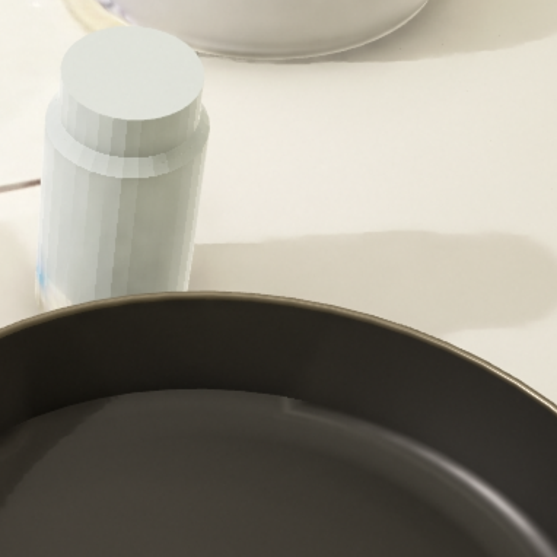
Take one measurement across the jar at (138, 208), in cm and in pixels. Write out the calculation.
Actual size ~ 4.8 cm
Endpoints: (39, 201), (198, 213)
Size in the image = sqrt((198 - 39)**2 + (213 - 201)**2) = 159 px
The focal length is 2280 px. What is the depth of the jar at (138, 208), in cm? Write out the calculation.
Distance from the camera = focal length * actual size / size in the image = 2280 * 4.8 / 159 = 68.8 cm
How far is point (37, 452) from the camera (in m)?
0.632
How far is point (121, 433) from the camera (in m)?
0.639
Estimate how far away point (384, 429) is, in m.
0.643
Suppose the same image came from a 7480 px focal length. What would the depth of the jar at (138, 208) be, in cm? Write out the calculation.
Distance from the camera = focal length * actual size / size in the image = 7480 * 4.8 / 159 = 225.8 cm
